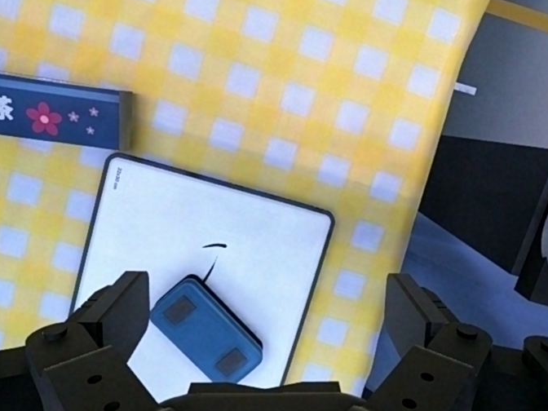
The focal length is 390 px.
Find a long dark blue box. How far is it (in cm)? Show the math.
Pixel: (47, 103)
Edges: (18, 136), (26, 74)
Apparent size = sqrt((26 - 18)^2 + (136 - 74)^2) = 63 px
Actual size: about 5.6 cm
Distance = focal length * actual size / apparent size = 390 * 5.6 / 63 = 34.7 cm
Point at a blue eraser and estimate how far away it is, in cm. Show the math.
Pixel: (236, 346)
Edges: (167, 291), (248, 373)
Apparent size = sqrt((248 - 167)^2 + (373 - 291)^2) = 115 px
Actual size: about 11.5 cm
Distance = focal length * actual size / apparent size = 390 * 11.5 / 115 = 39.0 cm
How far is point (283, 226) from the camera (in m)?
0.390
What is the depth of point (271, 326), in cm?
40.5
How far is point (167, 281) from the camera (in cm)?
39.1
